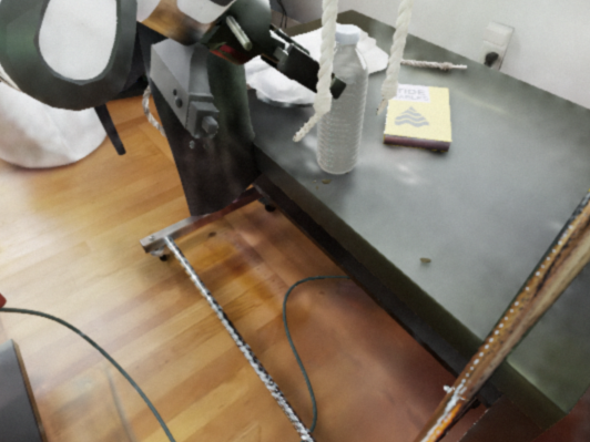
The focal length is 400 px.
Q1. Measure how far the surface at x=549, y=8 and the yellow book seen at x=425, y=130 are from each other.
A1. 72.3 centimeters

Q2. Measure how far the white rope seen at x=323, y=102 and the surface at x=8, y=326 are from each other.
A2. 97.1 centimeters

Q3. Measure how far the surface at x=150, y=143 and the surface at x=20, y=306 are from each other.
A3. 69.1 centimeters

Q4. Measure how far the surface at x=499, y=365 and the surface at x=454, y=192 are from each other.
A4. 26.6 centimeters

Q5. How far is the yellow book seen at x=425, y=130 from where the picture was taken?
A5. 64.0 centimeters

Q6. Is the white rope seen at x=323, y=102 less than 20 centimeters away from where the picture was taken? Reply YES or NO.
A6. NO

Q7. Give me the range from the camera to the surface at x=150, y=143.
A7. 144.8 centimeters

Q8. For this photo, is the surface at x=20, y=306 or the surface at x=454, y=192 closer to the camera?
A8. the surface at x=454, y=192

